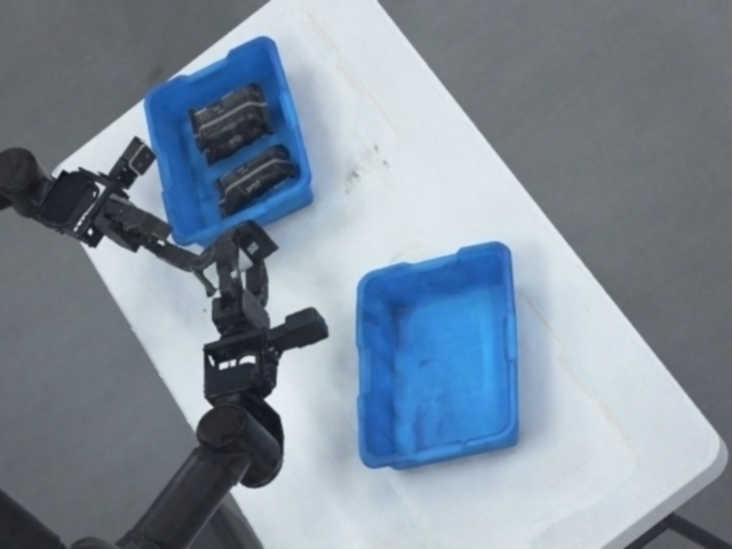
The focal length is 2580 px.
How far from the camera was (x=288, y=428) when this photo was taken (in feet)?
12.401

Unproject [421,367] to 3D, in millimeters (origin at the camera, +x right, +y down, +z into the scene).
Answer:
(80, 135, 3728)

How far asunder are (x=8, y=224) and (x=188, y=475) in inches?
74.83

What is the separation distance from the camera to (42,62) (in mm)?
5451

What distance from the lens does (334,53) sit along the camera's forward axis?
13.435ft

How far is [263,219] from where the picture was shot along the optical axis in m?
3.952

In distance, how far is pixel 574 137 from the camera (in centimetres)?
476.7

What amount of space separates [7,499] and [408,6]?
2003 mm

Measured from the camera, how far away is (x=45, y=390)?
5016mm

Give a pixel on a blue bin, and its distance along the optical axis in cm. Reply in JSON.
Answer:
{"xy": [446, 370], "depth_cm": 370.8}

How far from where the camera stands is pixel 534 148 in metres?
4.795

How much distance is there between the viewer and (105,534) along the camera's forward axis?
4787mm

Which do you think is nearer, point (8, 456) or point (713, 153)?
point (713, 153)

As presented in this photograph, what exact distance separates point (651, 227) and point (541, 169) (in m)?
0.269

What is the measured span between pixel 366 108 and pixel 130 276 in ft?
1.489

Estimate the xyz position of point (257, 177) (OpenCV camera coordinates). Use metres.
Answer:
(-0.167, -0.149, 3.984)

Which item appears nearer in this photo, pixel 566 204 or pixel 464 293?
pixel 464 293

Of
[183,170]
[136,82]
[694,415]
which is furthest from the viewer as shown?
[136,82]
